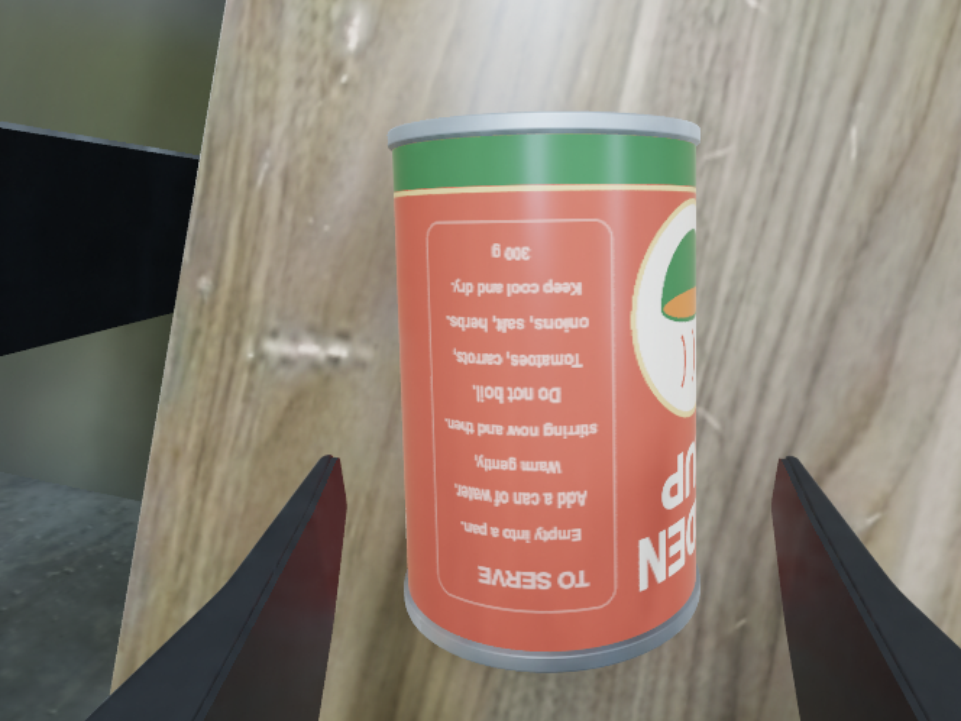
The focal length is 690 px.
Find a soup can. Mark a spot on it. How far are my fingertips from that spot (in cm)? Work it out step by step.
Where the fingertips would meet: pixel (559, 482), depth ~ 12.0 cm
Soup can: pixel (576, 272), depth ~ 12.2 cm
Ahead = object depth - fingertip depth = 12.2 - 12.0 = 0.2 cm
Right of the fingertips ~ 0.3 cm
Down from the fingertips ~ -3.6 cm
Total distance = sqrt(ahead**2 + right**2 + down**2) = sqrt(0.2**2 + 0.3**2 + (-3.6)**2) = 3.6 cm
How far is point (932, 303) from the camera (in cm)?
18.9
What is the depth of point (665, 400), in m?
0.133
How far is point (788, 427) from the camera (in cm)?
19.2
